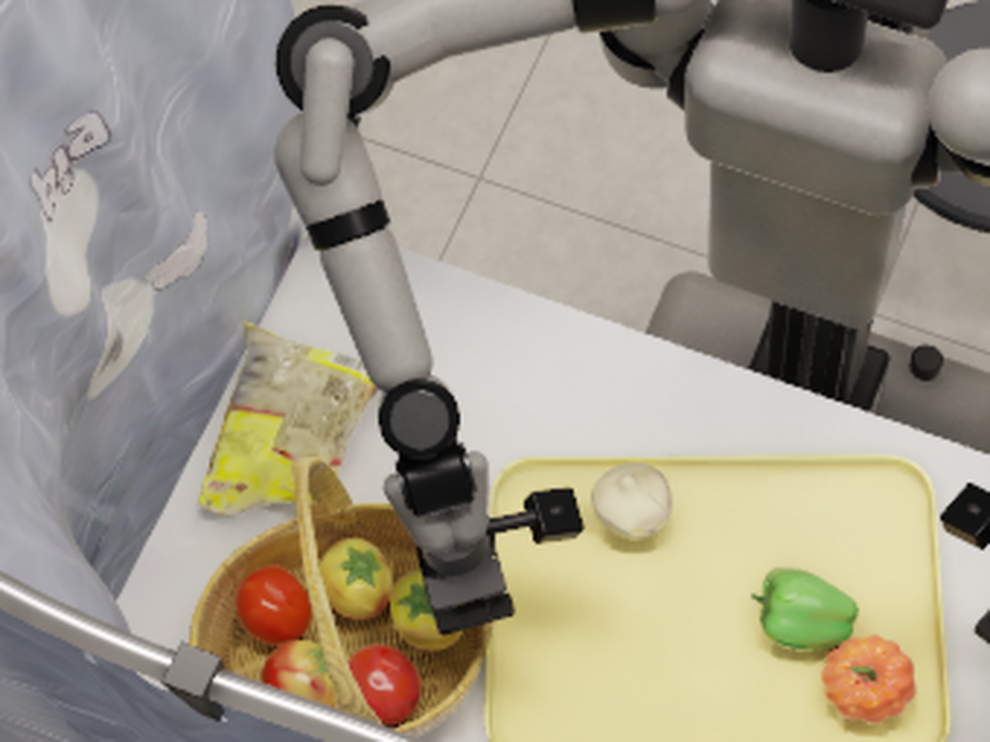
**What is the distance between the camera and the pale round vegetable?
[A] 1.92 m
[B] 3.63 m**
A

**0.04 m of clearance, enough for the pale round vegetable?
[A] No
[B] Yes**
A

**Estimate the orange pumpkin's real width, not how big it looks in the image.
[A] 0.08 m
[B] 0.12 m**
A

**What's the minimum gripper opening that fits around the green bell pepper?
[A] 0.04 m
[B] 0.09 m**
B

